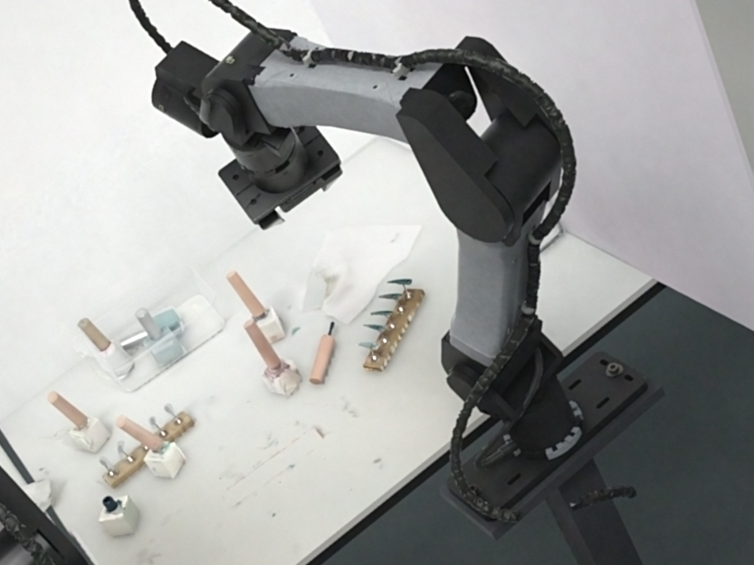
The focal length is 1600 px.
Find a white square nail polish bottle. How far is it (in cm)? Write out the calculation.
Position in the image: (113, 511)
Edges: (99, 515), (138, 515)
Apparent span = 138 - 99 = 39 px
Real span ≈ 4.2 cm
Distance from the camera = focal length * real span / apparent span = 1600 * 4.2 / 39 = 172.3 cm
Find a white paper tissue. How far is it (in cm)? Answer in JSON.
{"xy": [358, 255], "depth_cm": 182.3}
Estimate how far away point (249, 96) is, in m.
1.299
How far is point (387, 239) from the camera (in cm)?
182.0
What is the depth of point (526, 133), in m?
1.183
